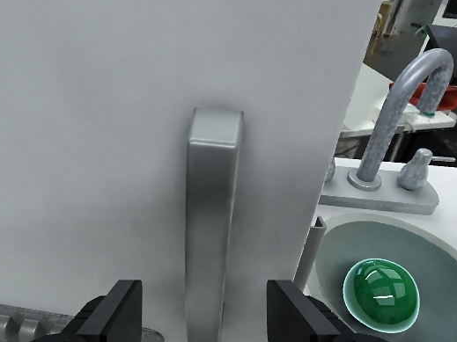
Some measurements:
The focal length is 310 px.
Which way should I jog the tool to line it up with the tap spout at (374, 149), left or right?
The answer is right.
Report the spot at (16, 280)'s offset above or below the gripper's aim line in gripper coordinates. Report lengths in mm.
The TCP, moving up or down in gripper coordinates to center on the spot at (16, 280), needs to go 11 millimetres down.
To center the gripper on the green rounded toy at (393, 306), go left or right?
Should be right.
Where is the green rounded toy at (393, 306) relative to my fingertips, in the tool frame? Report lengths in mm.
Go 171 millimetres right, 73 millimetres down and 186 millimetres forward.
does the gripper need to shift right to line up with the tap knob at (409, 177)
Yes.
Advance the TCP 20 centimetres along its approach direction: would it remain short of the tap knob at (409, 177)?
Yes.
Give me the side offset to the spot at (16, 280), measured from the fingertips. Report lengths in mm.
Something like 95 millimetres left.
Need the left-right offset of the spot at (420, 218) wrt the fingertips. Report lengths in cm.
Estimate: 24.3 centimetres right.
